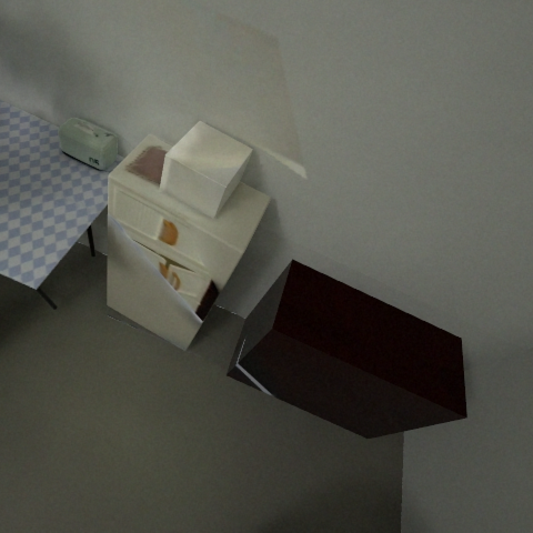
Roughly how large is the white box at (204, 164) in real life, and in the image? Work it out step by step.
Physical size ≈ 24.5 cm
Edge pixels: (183, 203), (222, 132)
Size in the image = √((222 − 183)² + (203 − 132)²) = 81 px
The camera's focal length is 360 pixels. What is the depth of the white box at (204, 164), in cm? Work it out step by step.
Depth = focal length × physical size / size in the image = 360 × 24.5 / 81 = 108.9 cm
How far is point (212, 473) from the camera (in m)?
1.523
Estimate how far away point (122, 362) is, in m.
1.660
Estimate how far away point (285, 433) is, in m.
1.695
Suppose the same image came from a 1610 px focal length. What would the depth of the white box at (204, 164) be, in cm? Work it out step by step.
Depth = focal length × physical size / size in the image = 1610 × 24.5 / 81 = 487.0 cm
